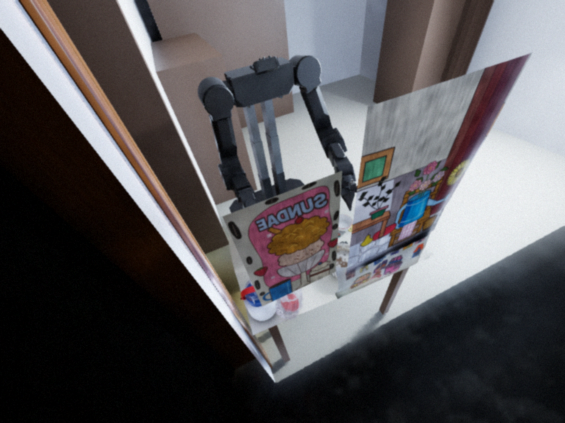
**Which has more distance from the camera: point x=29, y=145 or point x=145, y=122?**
Point x=145, y=122

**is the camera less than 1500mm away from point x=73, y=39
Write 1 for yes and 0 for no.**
1

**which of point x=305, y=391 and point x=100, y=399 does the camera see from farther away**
Point x=305, y=391

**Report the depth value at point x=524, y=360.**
1169mm

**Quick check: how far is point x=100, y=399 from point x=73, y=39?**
1136mm

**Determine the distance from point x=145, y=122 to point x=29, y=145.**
882mm

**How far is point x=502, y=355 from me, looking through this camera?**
1191mm

